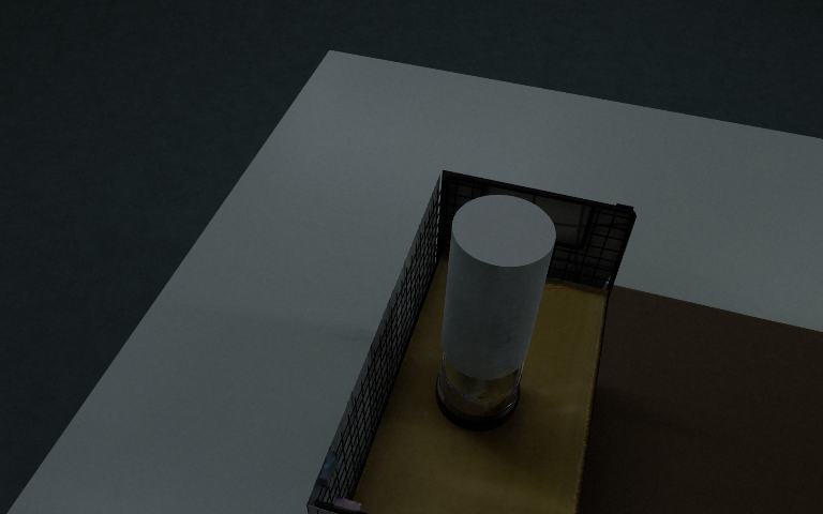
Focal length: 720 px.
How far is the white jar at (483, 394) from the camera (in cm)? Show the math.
Actual span ≈ 6.4 cm
Opposite edges: (435, 389), (519, 398)
Span in the image = √((519 − 435)² + (398 − 389)²) = 84 px
Distance from the camera = focal length × actual span ÷ span in the image = 720 × 6.4 ÷ 84 = 54.9 cm
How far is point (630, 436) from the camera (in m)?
0.717
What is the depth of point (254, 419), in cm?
72.1
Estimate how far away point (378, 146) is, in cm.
102.6
